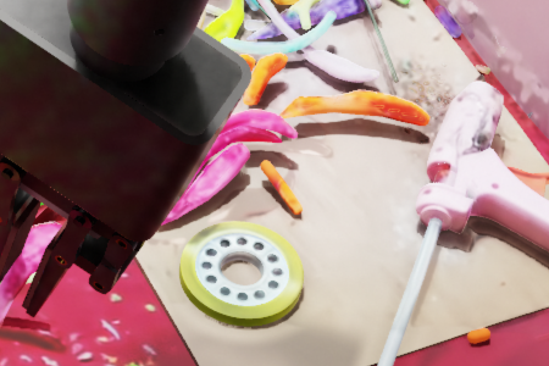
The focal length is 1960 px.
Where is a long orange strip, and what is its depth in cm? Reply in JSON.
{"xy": [401, 106], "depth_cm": 112.9}
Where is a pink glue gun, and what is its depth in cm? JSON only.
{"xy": [502, 200], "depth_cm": 108.6}
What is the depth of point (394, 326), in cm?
103.3
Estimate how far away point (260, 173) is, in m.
1.101
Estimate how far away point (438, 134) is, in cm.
111.8
